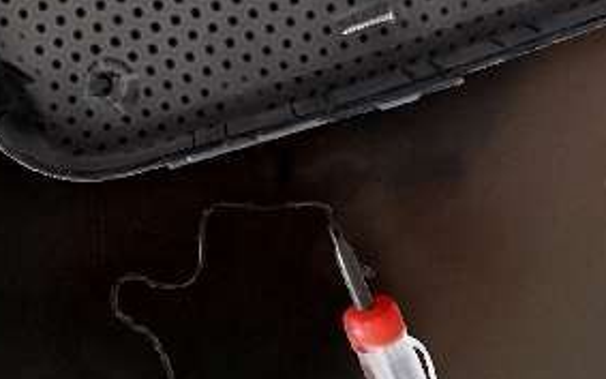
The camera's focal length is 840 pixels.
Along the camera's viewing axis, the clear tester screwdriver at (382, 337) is 8 in out.
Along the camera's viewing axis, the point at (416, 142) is 8 in out.
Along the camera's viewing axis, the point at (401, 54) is 8 in out.
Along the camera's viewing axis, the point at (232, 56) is 7 in out.
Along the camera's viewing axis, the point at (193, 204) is 8 in out.
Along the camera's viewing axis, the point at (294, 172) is 8 in out.
